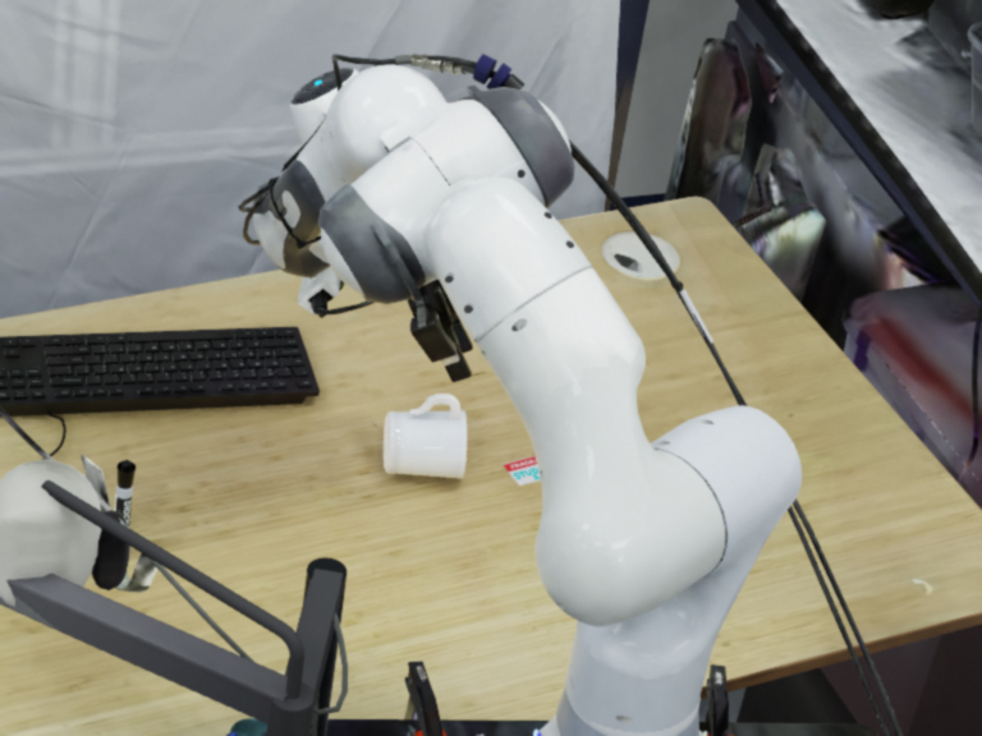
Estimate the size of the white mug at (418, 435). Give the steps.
Physical size ≈ 9.2 cm
Endpoints: (383, 435), (466, 435)
Size in pixels = 466 - 383 = 83 px
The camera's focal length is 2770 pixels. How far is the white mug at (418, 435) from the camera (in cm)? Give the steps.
Distance = focal length × physical size / size in pixels = 2770 × 9.2 / 83 = 307.0 cm
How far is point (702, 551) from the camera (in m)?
2.102
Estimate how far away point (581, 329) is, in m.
2.115
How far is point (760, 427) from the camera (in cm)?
217.4
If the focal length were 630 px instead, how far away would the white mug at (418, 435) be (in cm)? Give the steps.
Distance = focal length × physical size / size in pixels = 630 × 9.2 / 83 = 69.8 cm
